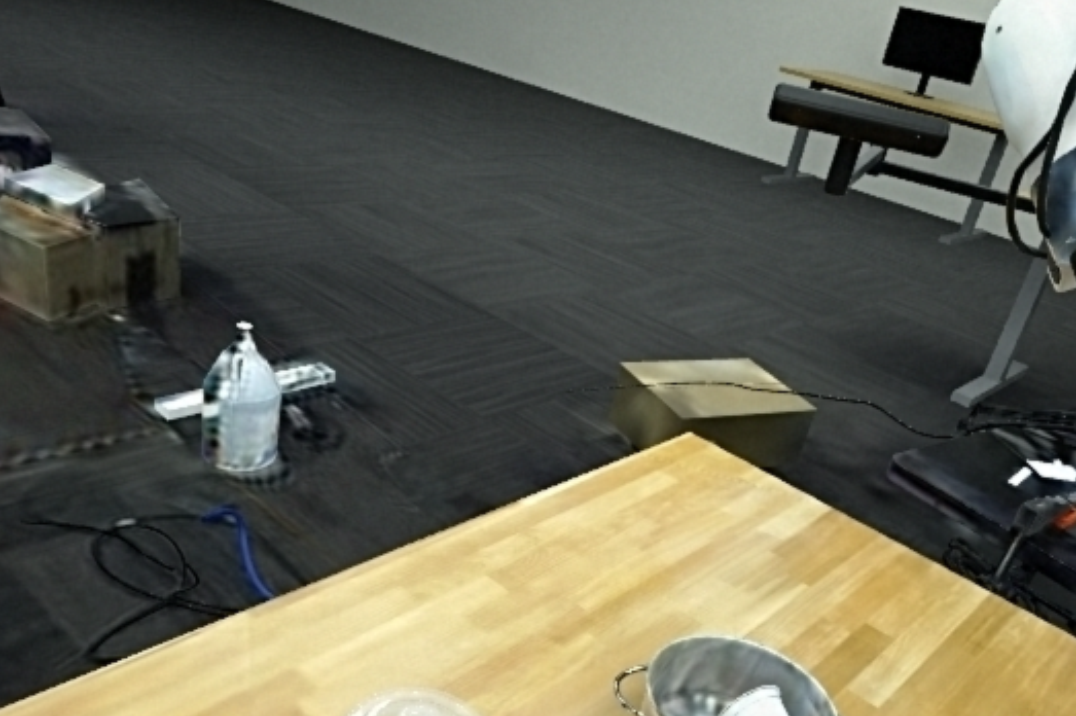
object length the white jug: 1.1 feet.
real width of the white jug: 0.6 feet.
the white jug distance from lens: 6.9 feet.
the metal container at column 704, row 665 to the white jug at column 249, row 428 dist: 5.5 feet.
